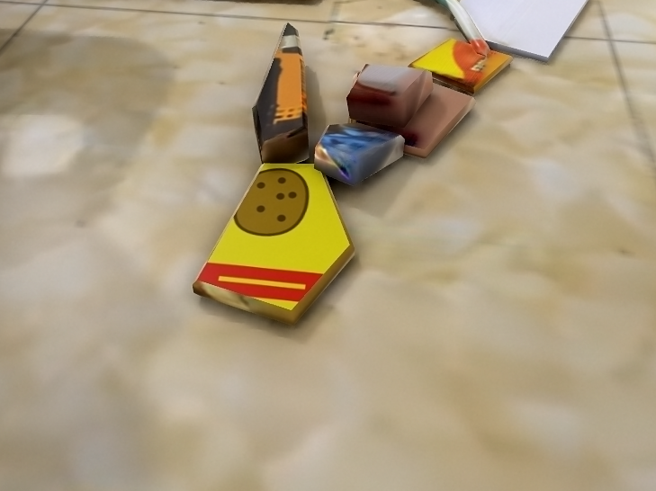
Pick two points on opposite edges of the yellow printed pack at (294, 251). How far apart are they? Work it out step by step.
Physical span ≈ 7.1 cm
Opposite edges: (231, 215), (336, 275)
Span in pixels = √((336 − 231)² + (275 − 215)²) = 121 px
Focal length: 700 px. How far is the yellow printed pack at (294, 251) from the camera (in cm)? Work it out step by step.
Distance from the camera = focal length × physical span ÷ span in pixels = 700 × 7.1 ÷ 121 = 41.1 cm
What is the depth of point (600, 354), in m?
0.344
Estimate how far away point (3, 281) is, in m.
0.386
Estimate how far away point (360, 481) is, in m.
0.299
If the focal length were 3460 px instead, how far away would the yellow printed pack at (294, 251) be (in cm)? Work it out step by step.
Distance from the camera = focal length × physical span ÷ span in pixels = 3460 × 7.1 ÷ 121 = 203.0 cm
